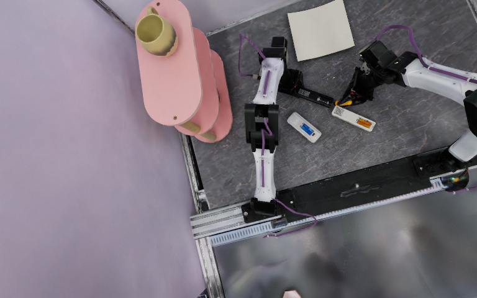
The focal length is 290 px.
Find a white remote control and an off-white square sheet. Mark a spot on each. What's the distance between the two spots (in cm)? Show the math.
White remote control: pixel (353, 116), depth ≈ 103.0 cm
Off-white square sheet: pixel (324, 39), depth ≈ 109.9 cm
Gap across the image ≈ 31.2 cm
Depth gap = 109.9 − 103.0 = 6.9 cm
Total distance = √(gap across the image² + depth gap²) = √(31.2² + 6.9²) = 32.0 cm
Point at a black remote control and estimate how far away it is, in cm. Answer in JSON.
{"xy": [307, 92], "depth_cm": 108.3}
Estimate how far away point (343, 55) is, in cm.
108.5
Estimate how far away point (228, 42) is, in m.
1.201
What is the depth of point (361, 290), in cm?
96.9
